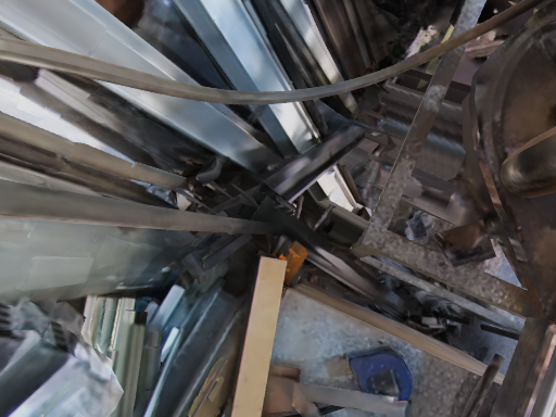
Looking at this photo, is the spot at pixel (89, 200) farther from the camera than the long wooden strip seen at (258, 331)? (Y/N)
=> N
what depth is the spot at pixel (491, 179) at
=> about 0.456 m
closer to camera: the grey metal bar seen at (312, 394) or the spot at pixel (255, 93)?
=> the spot at pixel (255, 93)
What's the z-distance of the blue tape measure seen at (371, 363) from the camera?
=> about 0.479 m
